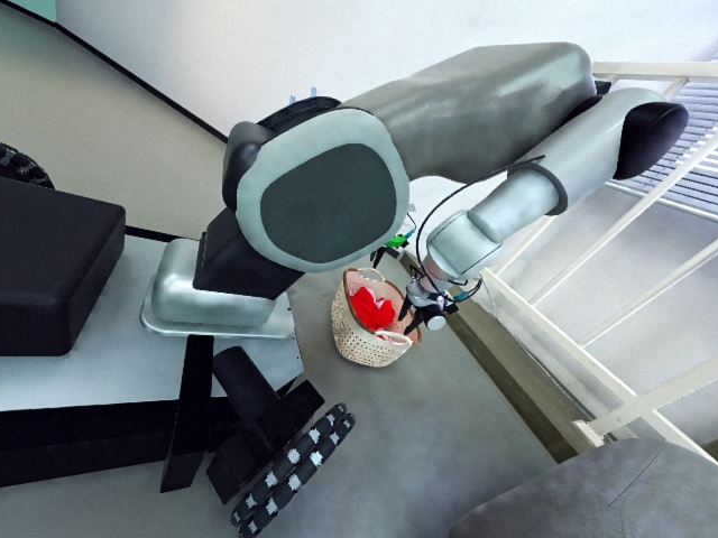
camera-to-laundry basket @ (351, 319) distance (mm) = 670
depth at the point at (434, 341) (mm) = 1053
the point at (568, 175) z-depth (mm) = 315
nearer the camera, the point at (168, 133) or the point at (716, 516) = point at (716, 516)
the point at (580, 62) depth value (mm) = 341
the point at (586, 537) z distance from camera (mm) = 287
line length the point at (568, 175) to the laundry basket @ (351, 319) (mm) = 503
